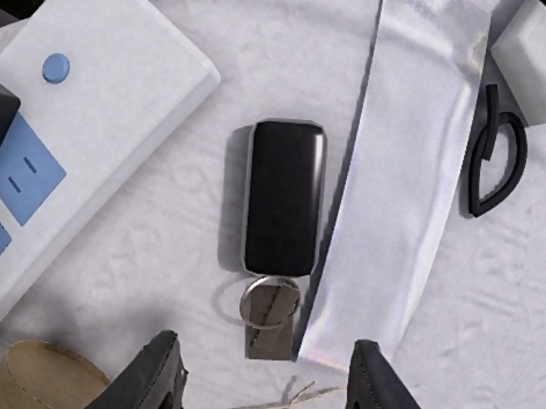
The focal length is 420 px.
The black car key: how wide (centimeters)? No need to be exact. Digits only.
3
From where this photo was taken, how far away is the black car key (centimeters)? No need to be exact. Digits only.
15
